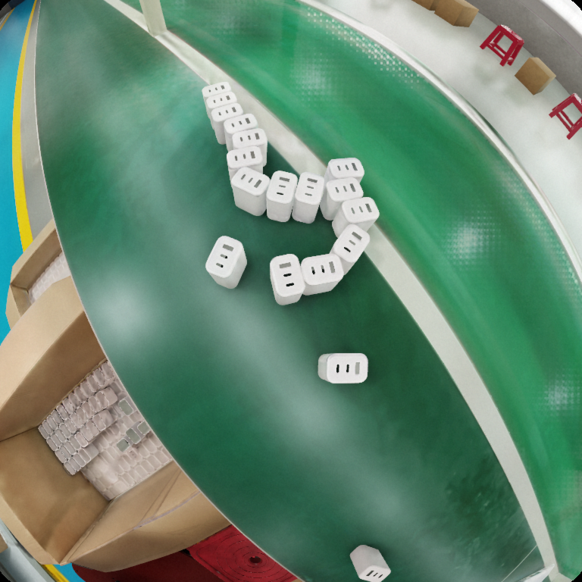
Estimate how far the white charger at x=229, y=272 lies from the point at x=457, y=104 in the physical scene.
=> approx. 23.9 inches
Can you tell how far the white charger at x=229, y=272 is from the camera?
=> approx. 10.9 inches
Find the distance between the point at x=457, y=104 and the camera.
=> approx. 17.4 inches
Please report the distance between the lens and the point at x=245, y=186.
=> approx. 11.8 inches
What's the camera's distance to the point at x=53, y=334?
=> approx. 13.1 inches
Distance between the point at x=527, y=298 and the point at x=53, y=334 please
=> approx. 31.4 inches
